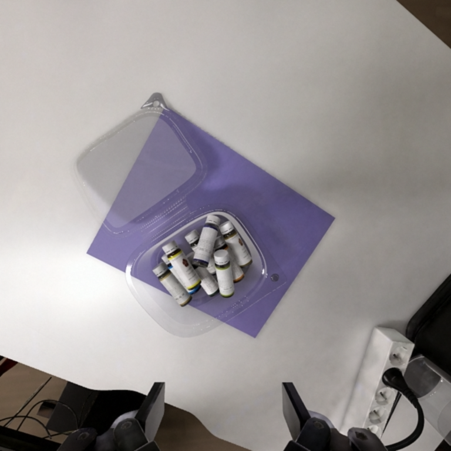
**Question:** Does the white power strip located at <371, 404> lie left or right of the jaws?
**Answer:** right

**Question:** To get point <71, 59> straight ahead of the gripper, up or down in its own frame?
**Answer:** up

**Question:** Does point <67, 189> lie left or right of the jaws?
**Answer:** left

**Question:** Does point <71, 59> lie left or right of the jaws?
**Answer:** left

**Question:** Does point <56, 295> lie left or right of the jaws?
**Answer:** left

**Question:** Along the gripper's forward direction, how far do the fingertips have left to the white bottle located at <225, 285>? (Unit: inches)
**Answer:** 5.7 in

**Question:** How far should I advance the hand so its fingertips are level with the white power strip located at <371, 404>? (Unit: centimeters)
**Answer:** 24.7 cm

